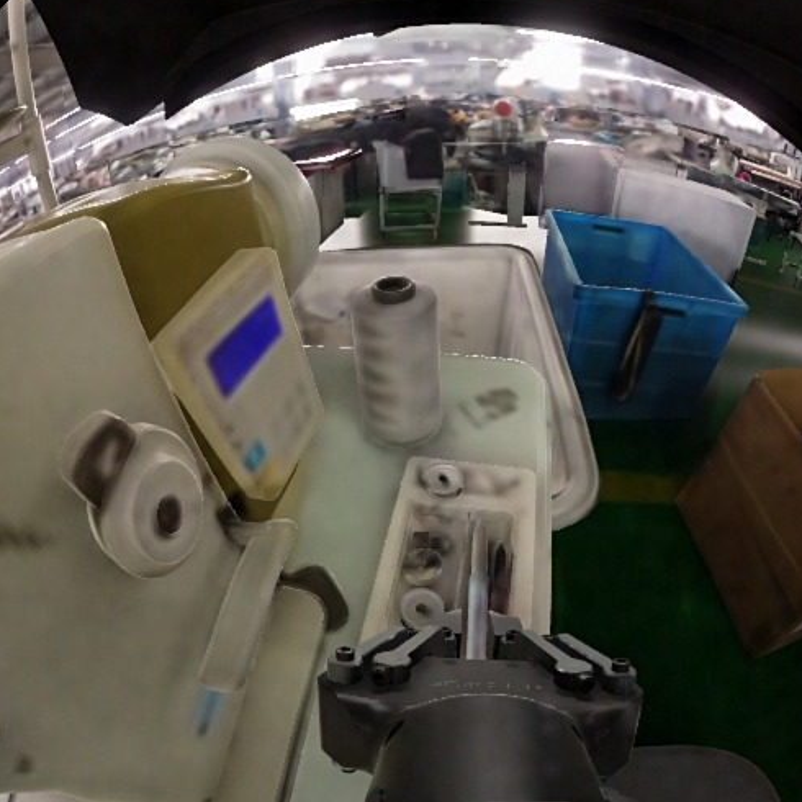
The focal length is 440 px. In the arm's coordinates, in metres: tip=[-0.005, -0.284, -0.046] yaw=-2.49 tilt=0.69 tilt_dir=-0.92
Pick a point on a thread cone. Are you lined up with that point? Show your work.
Thread cone: pixel (405, 408)
Spot straight below the gripper: (473, 622)
Gap right in the picture ≈ -0.052 m
Gap up in the picture ≈ 0.129 m
Picture right, in the arm's axes = (cos(yaw), sin(yaw)) = (cos(-2.49), sin(-2.49)) = (-0.795, -0.606)
Picture up, in the arm's axes = (-sin(yaw), cos(yaw)) = (0.606, -0.795)
Move = gap right × picture right + gap up × picture up = -0.052 × (-0.795, -0.606) + 0.129 × (0.606, -0.795) = (0.120, -0.071) m
Target = tip + move = (-0.005, -0.284) + (0.120, -0.071) = (0.115, -0.355) m
Distance to move = √(0.120² + (-0.071)²) = 0.139 m
Lined up (within 0.02 m)? 0.139 ≥ 0.02, so no
